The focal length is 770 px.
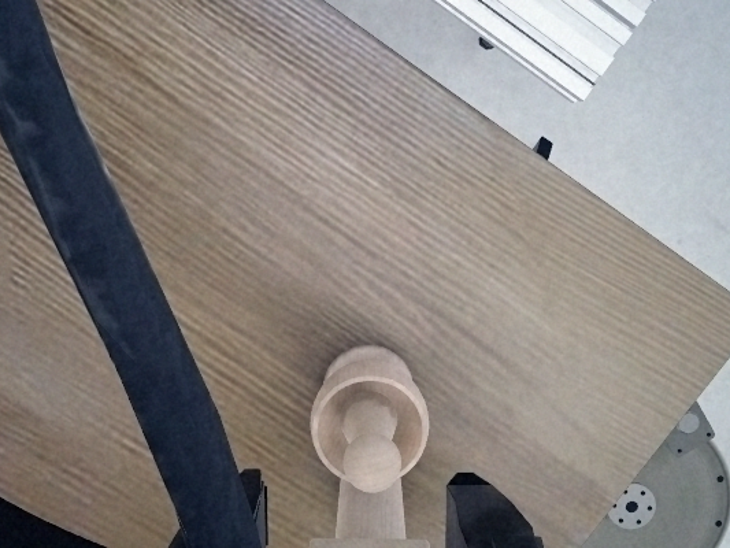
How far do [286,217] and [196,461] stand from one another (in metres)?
0.29

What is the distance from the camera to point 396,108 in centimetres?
34.0

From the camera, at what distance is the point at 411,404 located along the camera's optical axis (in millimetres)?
312

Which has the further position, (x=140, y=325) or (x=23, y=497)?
(x=23, y=497)

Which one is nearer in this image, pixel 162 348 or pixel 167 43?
pixel 162 348

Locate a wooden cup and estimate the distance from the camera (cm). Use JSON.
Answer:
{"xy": [328, 436], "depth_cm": 31.5}

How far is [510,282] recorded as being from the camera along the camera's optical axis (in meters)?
0.35

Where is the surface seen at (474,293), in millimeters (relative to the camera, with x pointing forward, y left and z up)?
(353, -50, -9)

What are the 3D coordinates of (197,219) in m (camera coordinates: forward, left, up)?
(0.347, 0.075, 0.024)

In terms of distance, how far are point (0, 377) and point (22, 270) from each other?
0.05 meters

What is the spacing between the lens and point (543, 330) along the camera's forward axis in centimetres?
35.6

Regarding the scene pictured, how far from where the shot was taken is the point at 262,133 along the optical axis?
341 millimetres

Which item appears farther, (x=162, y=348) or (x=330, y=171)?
(x=330, y=171)

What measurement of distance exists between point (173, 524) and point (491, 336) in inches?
6.96

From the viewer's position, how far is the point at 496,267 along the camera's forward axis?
0.35m

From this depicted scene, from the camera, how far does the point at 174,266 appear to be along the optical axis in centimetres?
35.0

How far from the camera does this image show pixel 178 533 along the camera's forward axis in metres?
0.17

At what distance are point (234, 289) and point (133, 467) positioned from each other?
100mm
